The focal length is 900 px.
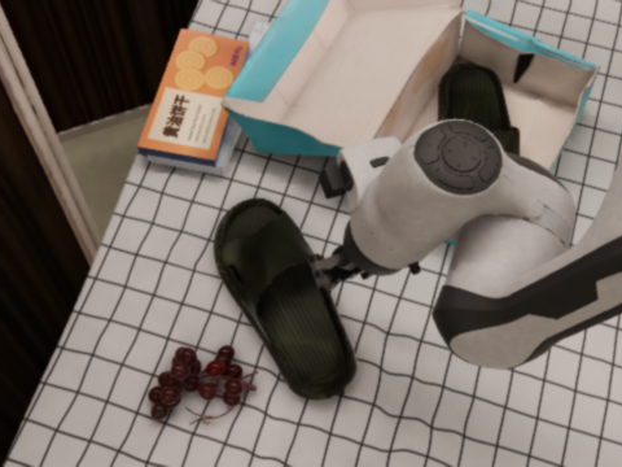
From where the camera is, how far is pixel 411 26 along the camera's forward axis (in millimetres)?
1242

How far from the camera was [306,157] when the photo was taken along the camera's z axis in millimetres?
1225

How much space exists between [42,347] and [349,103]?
0.604 meters

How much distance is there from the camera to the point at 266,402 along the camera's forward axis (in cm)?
106.6

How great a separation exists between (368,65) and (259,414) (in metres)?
0.493

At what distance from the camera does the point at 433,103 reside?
1.265 metres

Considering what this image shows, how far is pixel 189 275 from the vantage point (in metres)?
1.139

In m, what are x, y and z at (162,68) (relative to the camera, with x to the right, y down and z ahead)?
(-0.320, -0.356, 1.945)

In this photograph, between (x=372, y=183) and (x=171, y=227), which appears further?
(x=171, y=227)

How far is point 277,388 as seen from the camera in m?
1.074

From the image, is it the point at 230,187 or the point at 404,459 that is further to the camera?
the point at 230,187

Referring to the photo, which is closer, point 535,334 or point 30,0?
point 535,334

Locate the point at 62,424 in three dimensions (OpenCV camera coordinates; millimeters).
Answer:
(-289, 222, 1052)

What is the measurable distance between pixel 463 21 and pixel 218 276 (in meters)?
0.542

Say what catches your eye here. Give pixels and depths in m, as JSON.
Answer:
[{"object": "pale flat package", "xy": [231, 131], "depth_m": 1.216}, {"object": "dark green slipper", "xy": [302, 328], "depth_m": 1.094}]

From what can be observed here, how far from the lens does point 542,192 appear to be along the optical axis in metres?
0.766

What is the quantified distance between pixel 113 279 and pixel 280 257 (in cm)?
22.1

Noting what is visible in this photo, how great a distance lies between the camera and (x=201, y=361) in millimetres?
1089
